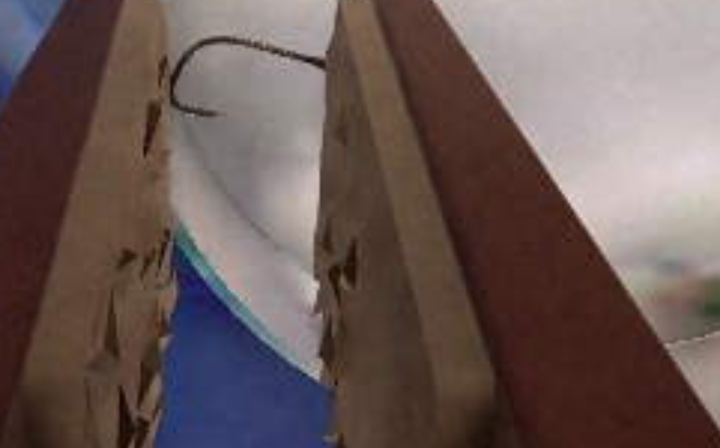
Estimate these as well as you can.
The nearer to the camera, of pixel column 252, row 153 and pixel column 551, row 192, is pixel column 551, row 192.
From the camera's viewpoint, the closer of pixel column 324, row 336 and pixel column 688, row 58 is pixel column 324, row 336.
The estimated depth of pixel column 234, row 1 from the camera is 4.0in.
